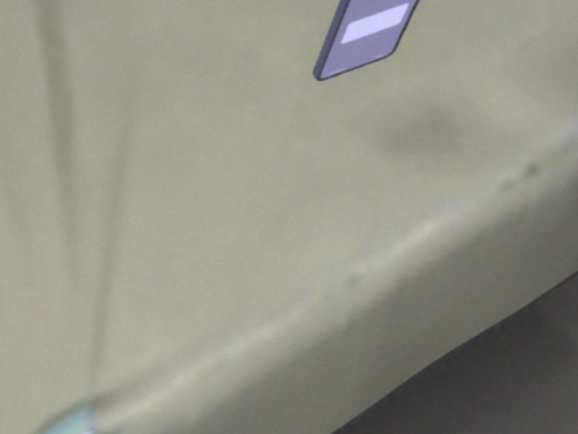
Q: the camera and the smartphone @ 362,42 less than 1.1 m apart?
A: no
Q: what is distance of the spot at pixel 137,126 to the camera
A: ~1.59 m
Q: The spot at pixel 267,2 — depth?
A: ~1.66 m
Q: At what distance from the camera does the spot at pixel 79,283 appear?
A: ~1.49 m
Q: Guess how far the spot at pixel 204,428 is from the lens.
A: ~1.47 m
Q: Now find how far the spot at pixel 437,240 is from the smartphone @ 362,42.
A: ~0.21 m
Q: How far is the spot at pixel 437,240 from where the picture was taken?
A: ~1.51 m
